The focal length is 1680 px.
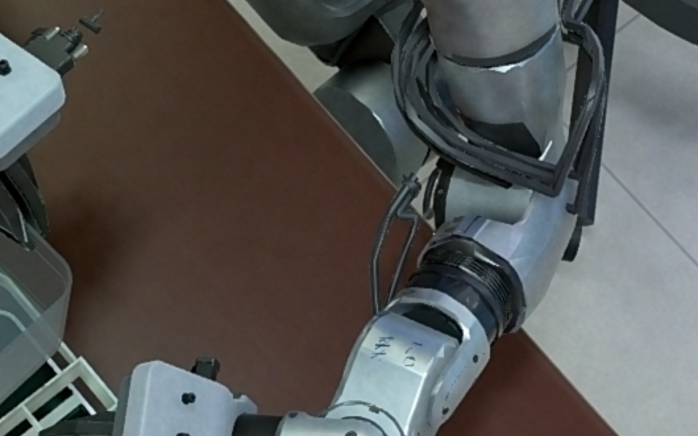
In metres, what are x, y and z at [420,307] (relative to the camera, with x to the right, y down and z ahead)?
(0.037, 0.047, 0.890)

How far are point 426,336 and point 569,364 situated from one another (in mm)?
1060

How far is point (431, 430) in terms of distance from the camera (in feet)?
2.85

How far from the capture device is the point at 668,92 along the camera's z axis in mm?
2033

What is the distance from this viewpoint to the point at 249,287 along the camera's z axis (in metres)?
1.08

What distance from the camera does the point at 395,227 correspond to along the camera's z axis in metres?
1.11

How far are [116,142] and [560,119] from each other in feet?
1.06

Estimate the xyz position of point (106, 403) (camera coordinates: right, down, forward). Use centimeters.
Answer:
(-13.8, 10.6, 95.2)

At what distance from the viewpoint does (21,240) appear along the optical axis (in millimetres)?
811

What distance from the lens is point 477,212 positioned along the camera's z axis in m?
0.93

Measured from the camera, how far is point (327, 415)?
2.794ft

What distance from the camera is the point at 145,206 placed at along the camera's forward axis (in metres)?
1.09

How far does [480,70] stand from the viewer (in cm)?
87.2

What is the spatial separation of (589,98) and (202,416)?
0.867ft

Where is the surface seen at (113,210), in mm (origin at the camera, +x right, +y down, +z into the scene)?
(-153, -5, 1086)
